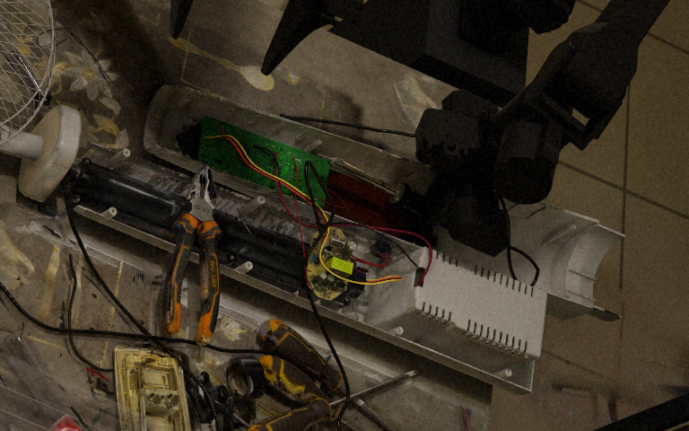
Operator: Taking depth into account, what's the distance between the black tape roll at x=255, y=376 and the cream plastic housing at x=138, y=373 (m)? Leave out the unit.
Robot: 0.1
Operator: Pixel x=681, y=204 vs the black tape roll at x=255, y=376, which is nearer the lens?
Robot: black tape roll at x=255, y=376
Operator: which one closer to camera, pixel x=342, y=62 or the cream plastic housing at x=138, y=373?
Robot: cream plastic housing at x=138, y=373
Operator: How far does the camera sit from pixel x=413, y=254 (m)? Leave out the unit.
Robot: 2.0
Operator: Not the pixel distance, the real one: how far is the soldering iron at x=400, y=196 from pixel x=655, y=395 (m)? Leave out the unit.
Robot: 1.3
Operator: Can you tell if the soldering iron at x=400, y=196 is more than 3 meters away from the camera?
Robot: No
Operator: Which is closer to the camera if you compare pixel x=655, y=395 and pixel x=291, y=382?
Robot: pixel x=291, y=382
